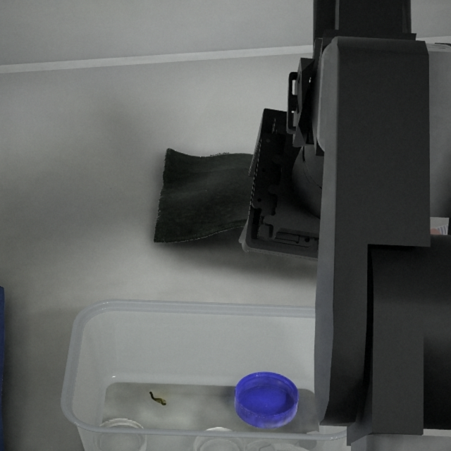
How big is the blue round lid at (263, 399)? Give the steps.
Real size ≈ 4.0 cm
Endpoints: (234, 399), (298, 399)
Size in pixels = 298 - 234 = 64 px
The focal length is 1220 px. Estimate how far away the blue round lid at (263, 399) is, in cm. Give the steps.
Distance from the camera = focal length × real size / size in pixels = 1220 × 4.0 / 64 = 76.2 cm
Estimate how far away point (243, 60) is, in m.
1.15
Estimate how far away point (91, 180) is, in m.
0.97
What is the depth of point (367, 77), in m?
0.38
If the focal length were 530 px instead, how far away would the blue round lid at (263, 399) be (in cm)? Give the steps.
Distance from the camera = focal length × real size / size in pixels = 530 × 4.0 / 64 = 33.1 cm
